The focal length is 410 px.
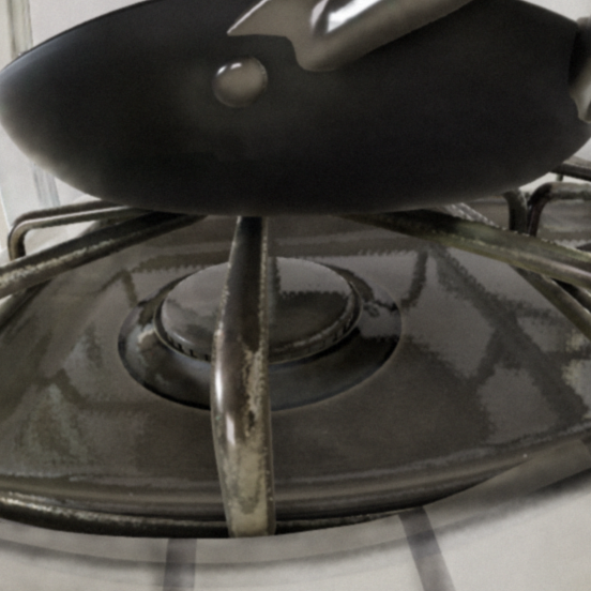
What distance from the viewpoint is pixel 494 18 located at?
4.1cm

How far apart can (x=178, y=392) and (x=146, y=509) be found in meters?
0.05

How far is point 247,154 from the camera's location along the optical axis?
58 mm

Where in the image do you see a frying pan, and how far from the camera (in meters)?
[476, 96], 0.050 meters

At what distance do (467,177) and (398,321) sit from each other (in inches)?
3.58

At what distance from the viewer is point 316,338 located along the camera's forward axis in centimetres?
13.1

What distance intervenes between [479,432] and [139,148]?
106 millimetres

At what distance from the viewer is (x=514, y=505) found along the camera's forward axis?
5.2cm

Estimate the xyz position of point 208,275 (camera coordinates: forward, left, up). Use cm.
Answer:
(17.3, 3.8, 0.9)

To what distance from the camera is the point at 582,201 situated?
258mm

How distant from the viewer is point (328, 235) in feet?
0.78

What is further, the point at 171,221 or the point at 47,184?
the point at 47,184

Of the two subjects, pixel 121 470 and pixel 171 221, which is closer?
pixel 121 470

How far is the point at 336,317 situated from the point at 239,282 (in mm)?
78

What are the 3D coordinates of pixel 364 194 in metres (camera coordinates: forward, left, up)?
(0.070, -0.012, 0.018)

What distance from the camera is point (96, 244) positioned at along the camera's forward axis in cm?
9.7

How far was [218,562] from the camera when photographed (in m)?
0.05

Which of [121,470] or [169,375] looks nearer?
[121,470]
